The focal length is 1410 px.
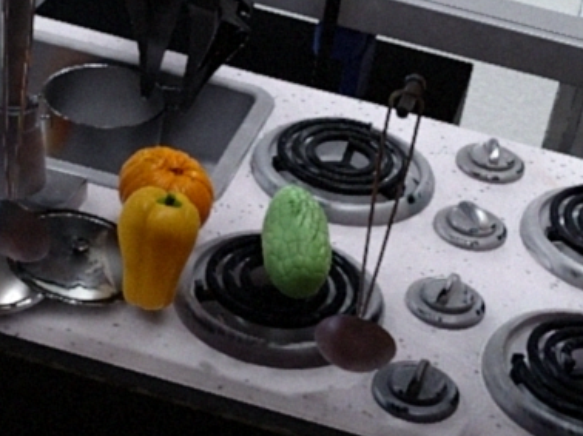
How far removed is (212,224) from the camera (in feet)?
3.096

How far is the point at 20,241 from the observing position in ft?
2.596

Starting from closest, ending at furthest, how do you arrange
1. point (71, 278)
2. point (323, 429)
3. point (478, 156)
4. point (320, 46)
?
point (323, 429), point (71, 278), point (478, 156), point (320, 46)

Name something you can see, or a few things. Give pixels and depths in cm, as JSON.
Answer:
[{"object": "green bitter melon", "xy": [298, 248], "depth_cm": 83.8}, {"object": "ladle", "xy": [364, 339], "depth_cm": 76.2}, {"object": "yellow bell pepper", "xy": [171, 224], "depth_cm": 82.5}]

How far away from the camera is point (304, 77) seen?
1398 mm

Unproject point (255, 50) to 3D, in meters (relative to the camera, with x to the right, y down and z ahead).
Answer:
(-0.037, -0.170, 1.432)

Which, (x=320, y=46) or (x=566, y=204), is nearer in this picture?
(x=566, y=204)

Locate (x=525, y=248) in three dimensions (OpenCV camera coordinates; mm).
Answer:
(162, 21, 971)

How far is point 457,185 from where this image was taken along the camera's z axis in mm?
1027

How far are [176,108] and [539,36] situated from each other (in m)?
0.341

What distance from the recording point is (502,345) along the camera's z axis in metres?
0.857

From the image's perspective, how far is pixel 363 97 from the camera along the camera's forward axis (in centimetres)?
138.1

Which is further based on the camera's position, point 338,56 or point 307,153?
point 338,56

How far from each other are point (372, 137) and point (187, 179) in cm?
18.5

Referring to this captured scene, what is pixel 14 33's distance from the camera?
85.5cm

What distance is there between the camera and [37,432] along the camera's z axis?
0.854m

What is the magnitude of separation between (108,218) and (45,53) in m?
0.239

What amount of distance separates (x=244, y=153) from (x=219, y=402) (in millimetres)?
259
